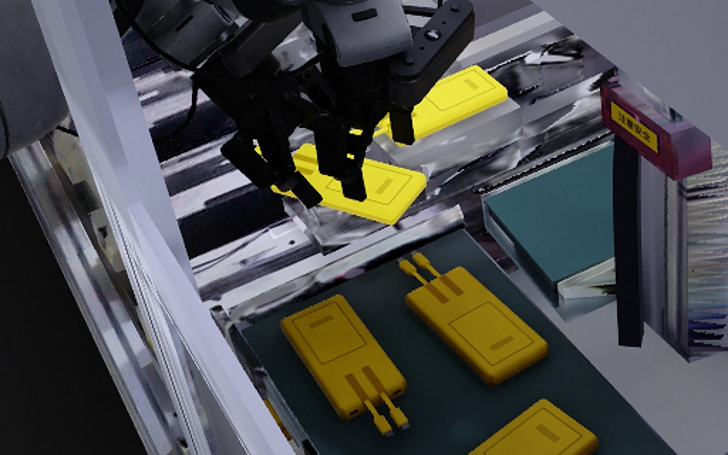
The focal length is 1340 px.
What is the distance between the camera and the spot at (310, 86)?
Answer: 1.35 m
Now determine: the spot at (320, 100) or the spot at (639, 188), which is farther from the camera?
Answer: the spot at (320, 100)
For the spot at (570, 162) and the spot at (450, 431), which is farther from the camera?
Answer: the spot at (570, 162)
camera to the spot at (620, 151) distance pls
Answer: 1.14 m
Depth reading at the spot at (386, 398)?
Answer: 1.20 m
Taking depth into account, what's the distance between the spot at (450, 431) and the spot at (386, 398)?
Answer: 0.06 m
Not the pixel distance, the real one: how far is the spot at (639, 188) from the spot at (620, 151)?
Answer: 0.05 m
